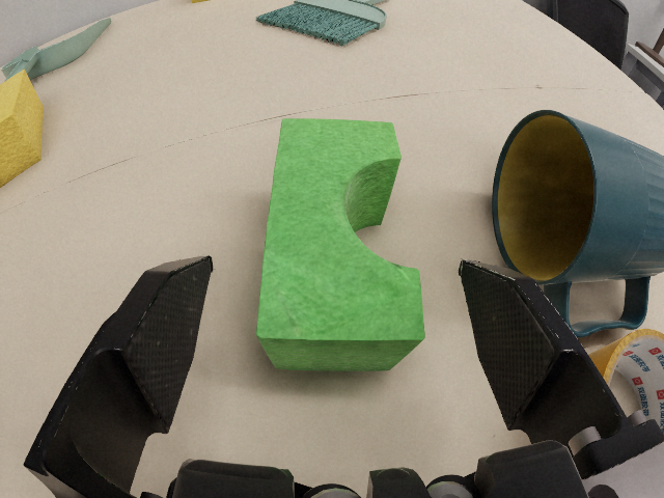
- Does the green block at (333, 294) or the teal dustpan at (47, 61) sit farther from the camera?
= teal dustpan
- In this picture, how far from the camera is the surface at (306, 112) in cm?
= 22.3
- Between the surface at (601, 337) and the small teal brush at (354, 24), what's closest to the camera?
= surface at (601, 337)
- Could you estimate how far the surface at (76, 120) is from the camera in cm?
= 22.1
